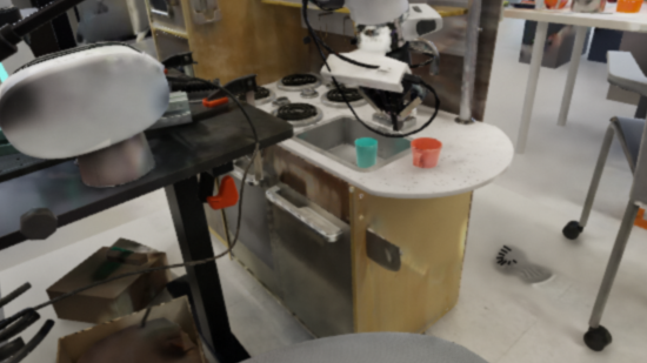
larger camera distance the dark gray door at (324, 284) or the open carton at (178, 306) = dark gray door
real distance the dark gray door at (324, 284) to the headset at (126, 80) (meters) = 0.68
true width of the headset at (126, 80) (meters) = 0.12
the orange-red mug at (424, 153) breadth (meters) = 0.05
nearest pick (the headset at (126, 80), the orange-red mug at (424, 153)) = headset
